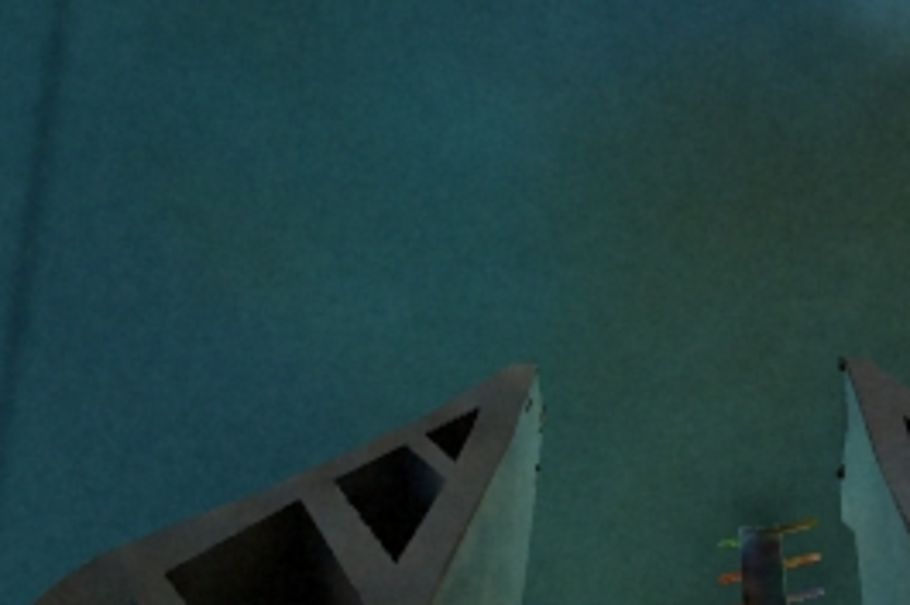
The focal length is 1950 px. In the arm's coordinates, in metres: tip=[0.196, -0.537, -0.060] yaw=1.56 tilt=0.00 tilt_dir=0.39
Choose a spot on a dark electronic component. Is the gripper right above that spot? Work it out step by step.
Dark electronic component: pixel (770, 596)
Spot straight below the gripper: (697, 318)
Offset right in the image ≈ 0.005 m
Offset up in the image ≈ -0.022 m
Image right, in the arm's axes = (cos(yaw), sin(yaw)) = (cos(1.56), sin(1.56)) = (0.011, 1.000)
Image up, in the arm's axes = (-sin(yaw), cos(yaw)) = (-1.000, 0.011)
Move = offset right * image right + offset up * image up = 0.005 * (0.011, 1.000) + (-0.022) * (-1.000, 0.011) = (0.022, 0.005) m
Goal = tip + move = (0.196, -0.537) + (0.022, 0.005) = (0.218, -0.532) m
Distance to move = sqrt(0.022^2 + 0.005^2) = 0.023 m
Lined up (within 0.02 m)? 0.023 >= 0.02, so no
